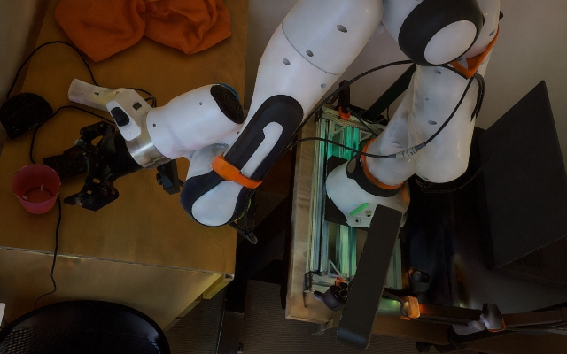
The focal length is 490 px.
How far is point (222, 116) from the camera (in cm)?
72.6
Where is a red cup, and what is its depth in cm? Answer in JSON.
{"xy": [40, 185], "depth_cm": 93.7}
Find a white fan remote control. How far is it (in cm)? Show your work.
Position in the image: (96, 102)
Endpoints: (94, 107), (98, 86)
Apparent size = sqrt((98 - 94)**2 + (107 - 86)**2) = 21 px
Actual size ~ 4.8 cm
Depth = focal length * actual size / apparent size = 490 * 4.8 / 21 = 112.0 cm
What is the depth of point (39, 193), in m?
0.941
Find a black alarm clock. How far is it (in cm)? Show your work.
Position in the image: (36, 111)
Endpoints: (13, 95), (32, 127)
Apparent size = sqrt((32 - 13)**2 + (127 - 95)**2) = 37 px
Actual size ~ 7.0 cm
Depth = focal length * actual size / apparent size = 490 * 7.0 / 37 = 92.7 cm
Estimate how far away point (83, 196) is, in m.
0.825
